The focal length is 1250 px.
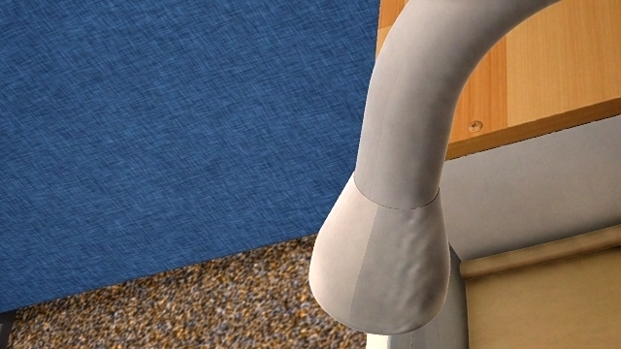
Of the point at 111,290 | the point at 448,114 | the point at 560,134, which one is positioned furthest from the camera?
the point at 111,290

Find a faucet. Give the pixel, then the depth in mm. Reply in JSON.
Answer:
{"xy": [367, 241], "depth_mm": 347}

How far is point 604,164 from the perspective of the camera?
2.031ft

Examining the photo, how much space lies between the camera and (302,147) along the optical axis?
1.261m

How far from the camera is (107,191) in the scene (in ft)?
4.404

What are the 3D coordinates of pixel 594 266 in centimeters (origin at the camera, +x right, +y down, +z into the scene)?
(14.8, 4.8, 65.3)

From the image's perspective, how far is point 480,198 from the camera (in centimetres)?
64.7

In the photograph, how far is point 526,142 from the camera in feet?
2.010

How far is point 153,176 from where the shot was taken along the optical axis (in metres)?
1.317

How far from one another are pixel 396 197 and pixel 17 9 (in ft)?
2.891

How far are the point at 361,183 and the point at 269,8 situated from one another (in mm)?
797

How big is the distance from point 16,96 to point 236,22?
0.830ft

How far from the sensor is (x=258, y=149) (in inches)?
49.98

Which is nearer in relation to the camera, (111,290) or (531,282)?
(531,282)

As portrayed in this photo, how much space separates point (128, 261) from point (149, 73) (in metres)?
0.309

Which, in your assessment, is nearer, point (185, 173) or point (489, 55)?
point (489, 55)

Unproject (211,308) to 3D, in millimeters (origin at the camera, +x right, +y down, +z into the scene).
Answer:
(-113, 152, 1417)

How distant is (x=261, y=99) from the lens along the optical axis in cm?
121.4
